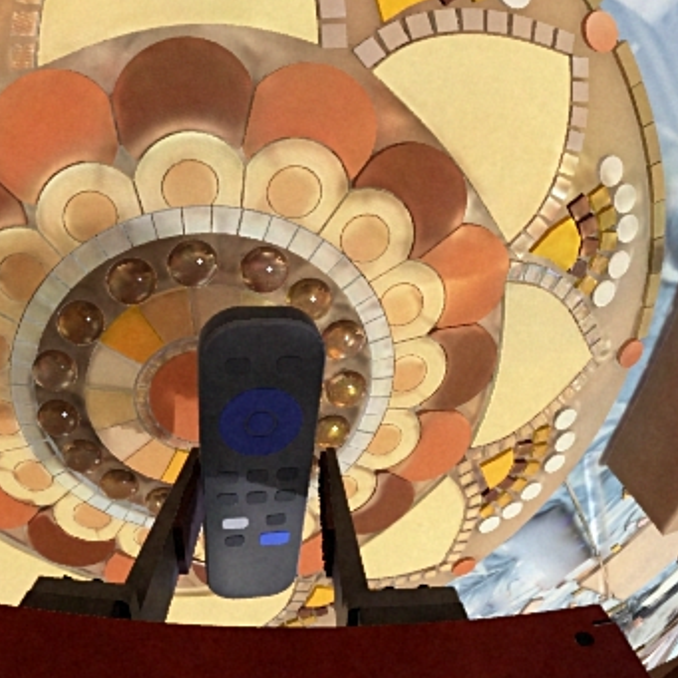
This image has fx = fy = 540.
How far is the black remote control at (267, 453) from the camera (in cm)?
19.3
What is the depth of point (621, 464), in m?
0.330
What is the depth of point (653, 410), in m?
0.301
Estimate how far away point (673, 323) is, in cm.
28.1
